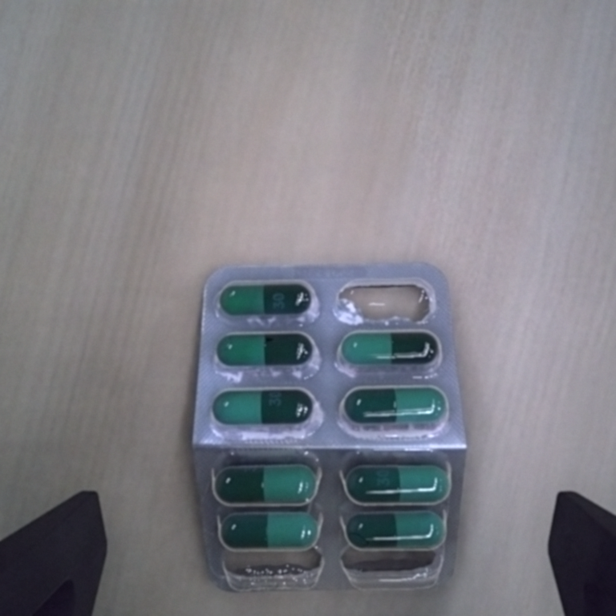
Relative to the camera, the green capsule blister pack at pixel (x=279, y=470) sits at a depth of 0.123 metres.
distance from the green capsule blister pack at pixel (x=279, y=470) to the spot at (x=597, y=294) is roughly 0.086 metres
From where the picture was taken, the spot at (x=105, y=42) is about 0.148 metres away.
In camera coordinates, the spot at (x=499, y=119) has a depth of 0.147 metres.
